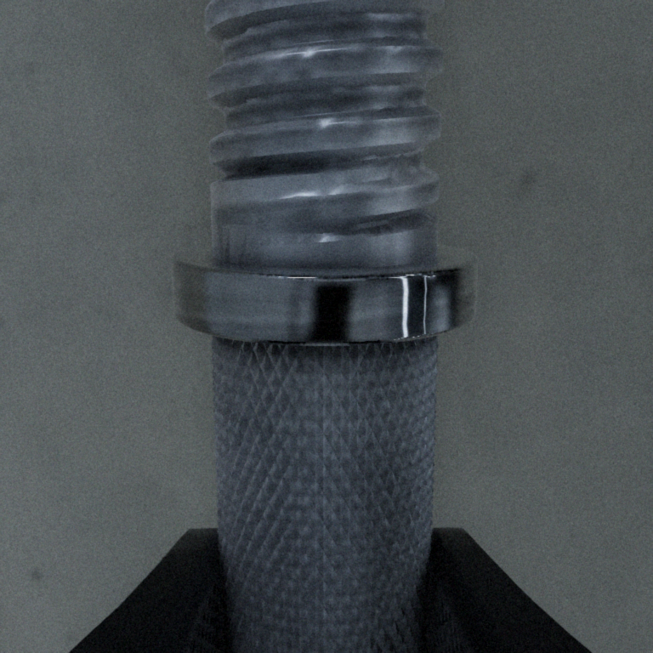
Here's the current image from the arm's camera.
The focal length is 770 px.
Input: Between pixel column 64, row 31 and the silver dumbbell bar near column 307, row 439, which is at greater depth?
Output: Pixel column 64, row 31 is the more distant one.
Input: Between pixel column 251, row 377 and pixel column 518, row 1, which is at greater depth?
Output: Pixel column 518, row 1 is the more distant one.
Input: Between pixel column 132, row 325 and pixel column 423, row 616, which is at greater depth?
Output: Pixel column 132, row 325 is the more distant one.
